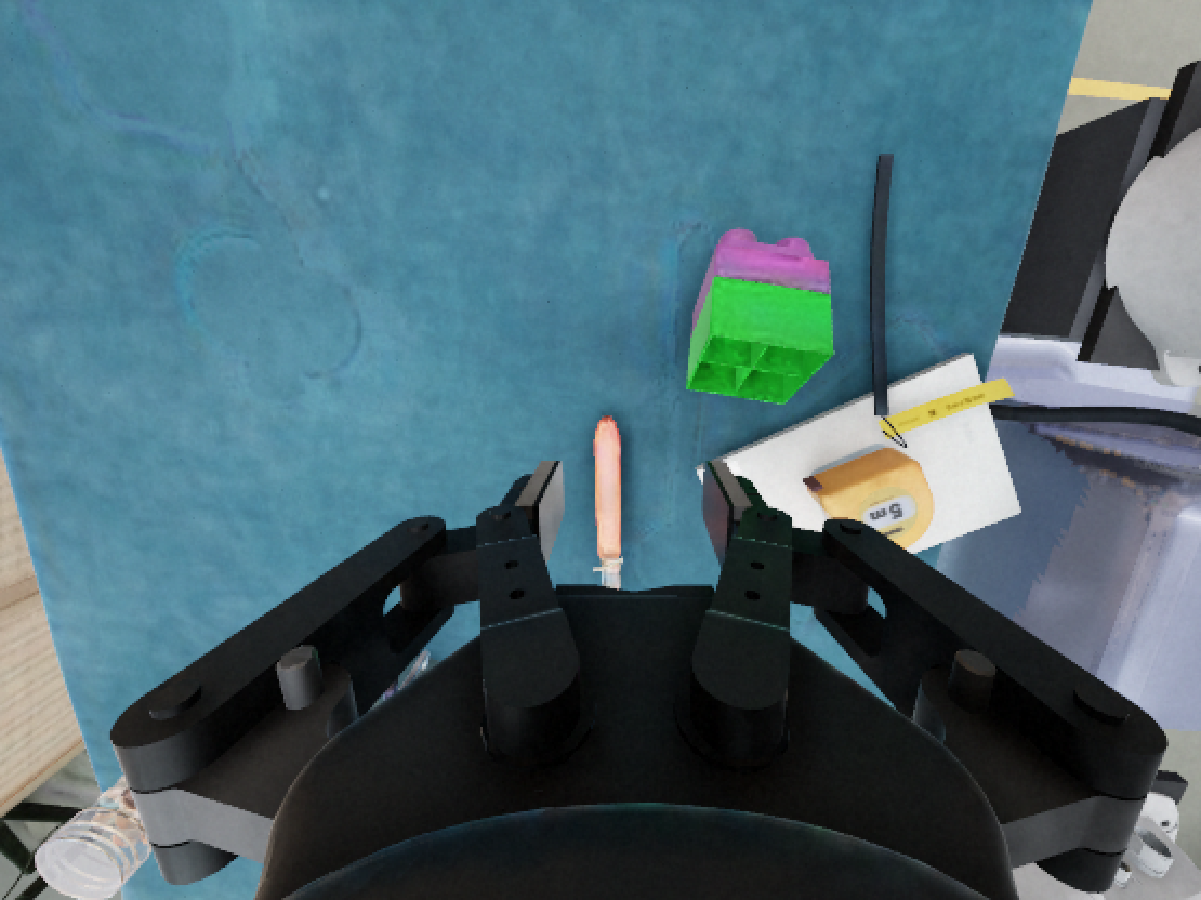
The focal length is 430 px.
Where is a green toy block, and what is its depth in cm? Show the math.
Position in the image: (726, 360)
Edge pixels: (692, 331), (833, 353)
Size in the image = sqrt((833 - 692)^2 + (353 - 331)^2) = 143 px
Physical size ≈ 7.6 cm
Distance from the camera = focal length * physical size / size in the image = 430 * 7.6 / 143 = 22.9 cm
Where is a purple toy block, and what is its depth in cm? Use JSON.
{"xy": [803, 275], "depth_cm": 22.6}
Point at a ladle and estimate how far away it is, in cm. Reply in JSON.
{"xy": [613, 513], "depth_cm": 29.8}
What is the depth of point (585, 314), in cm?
29.0
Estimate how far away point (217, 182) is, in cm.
27.6
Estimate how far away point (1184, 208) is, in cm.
23.7
